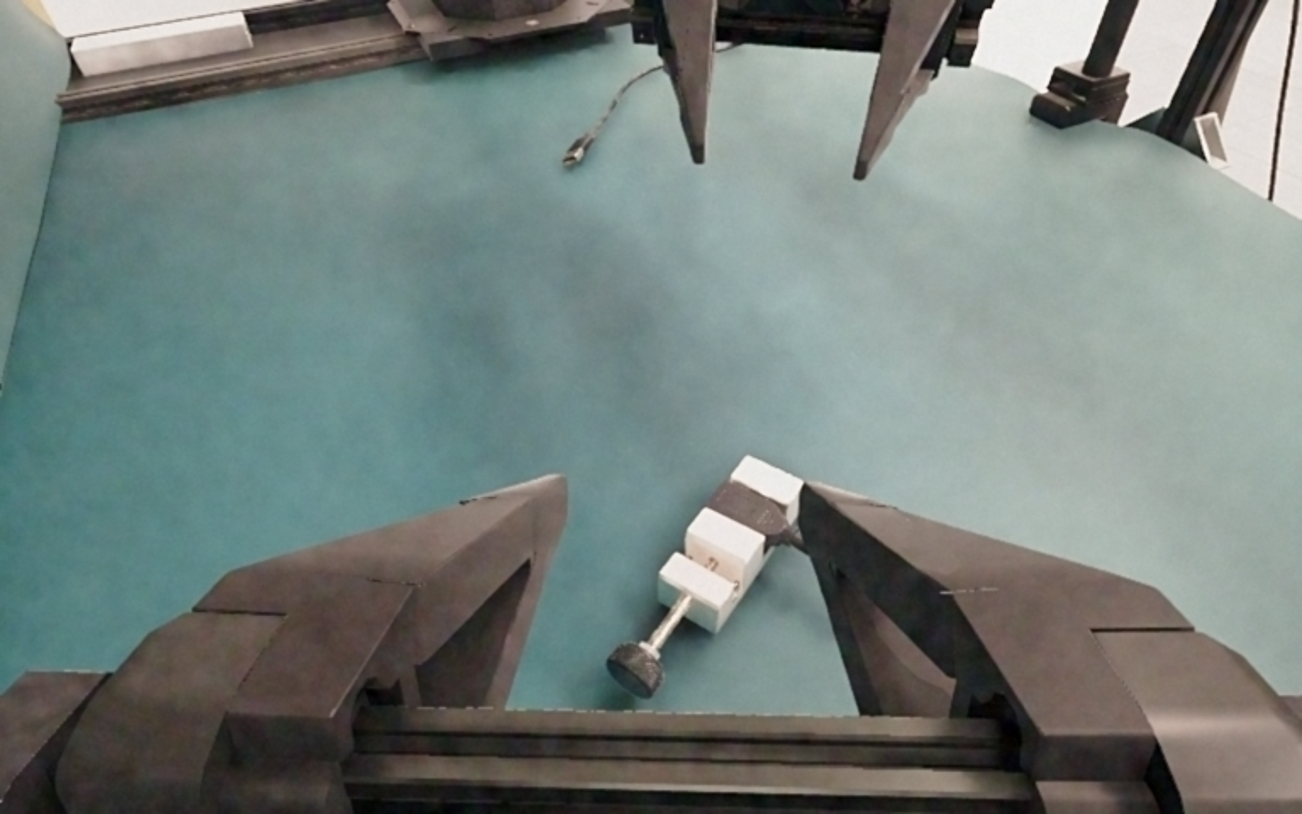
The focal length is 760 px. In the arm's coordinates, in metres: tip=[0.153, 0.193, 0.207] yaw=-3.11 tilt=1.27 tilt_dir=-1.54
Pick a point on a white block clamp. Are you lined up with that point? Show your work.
White block clamp: pixel (716, 557)
Where the gripper would land if it went straight down: (684, 735)
Gap right in the image ≈ 0.011 m
Gap up in the image ≈ 0.056 m
Image right, in the arm's axes = (cos(yaw), sin(yaw)) = (cos(-3.11), sin(-3.11)) = (-1.000, -0.032)
Image up, in the arm's axes = (-sin(yaw), cos(yaw)) = (0.032, -1.000)
Move = gap right * image right + gap up * image up = 0.011 * (-1.000, -0.032) + 0.056 * (0.032, -1.000) = (-0.009, -0.056) m
Goal = tip + move = (0.153, 0.193) + (-0.009, -0.056) = (0.144, 0.137) m
Distance to move = sqrt((-0.009)^2 + (-0.056)^2) = 0.057 m
Lined up (within 0.02 m)? 0.057 >= 0.02, so no
